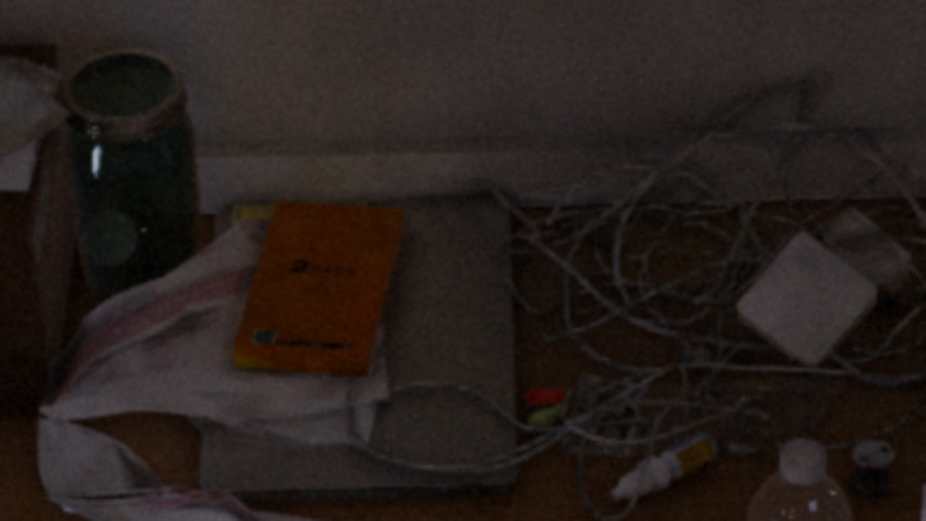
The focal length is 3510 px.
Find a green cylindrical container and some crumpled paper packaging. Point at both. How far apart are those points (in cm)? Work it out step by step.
Green cylindrical container: pixel (110, 149), depth ~ 245.5 cm
Crumpled paper packaging: pixel (3, 108), depth ~ 243.5 cm
Gap in the image plane ~ 7.9 cm
Depth gap = 245.5 - 243.5 = 2.0 cm
Total distance = sqrt(gap in the image plane**2 + depth gap**2) = sqrt(7.9**2 + 2.0**2) = 8.1 cm
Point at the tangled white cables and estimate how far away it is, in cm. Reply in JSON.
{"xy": [607, 213], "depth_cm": 250.2}
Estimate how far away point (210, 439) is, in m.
2.427
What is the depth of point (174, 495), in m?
2.360
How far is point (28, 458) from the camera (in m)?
2.450
